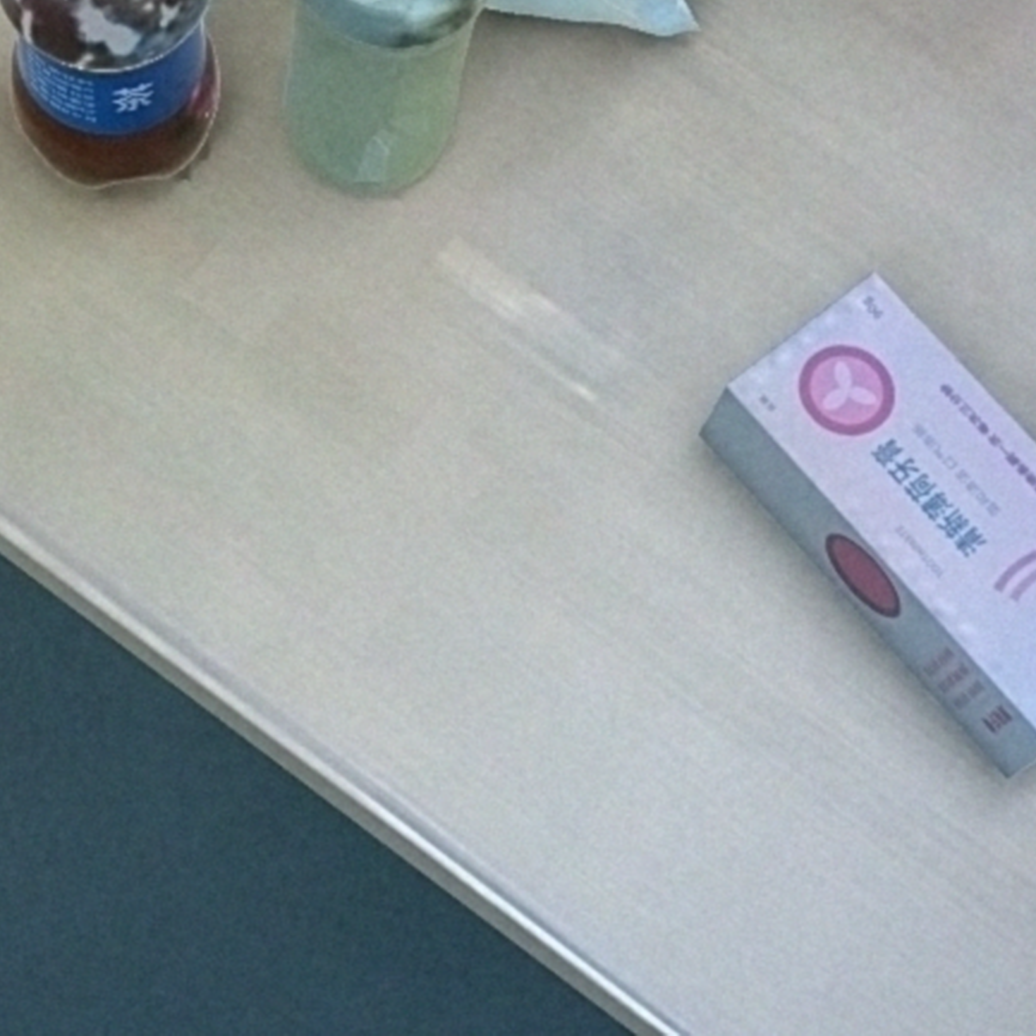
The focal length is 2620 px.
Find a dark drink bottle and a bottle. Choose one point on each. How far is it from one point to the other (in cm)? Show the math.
Dark drink bottle: at (70, 8), depth ≈ 71.1 cm
Bottle: at (369, 29), depth ≈ 71.4 cm
Offset across the image ≈ 8.2 cm
Depth offset = 71.4 - 71.1 = 0.3 cm
Straight-line distance = sqrt(offset across the image^2 + depth offset^2) = sqrt(8.2^2 + 0.3^2) = 8.2 cm
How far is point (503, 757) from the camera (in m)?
0.76
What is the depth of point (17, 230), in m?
0.82
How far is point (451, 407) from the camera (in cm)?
79.8
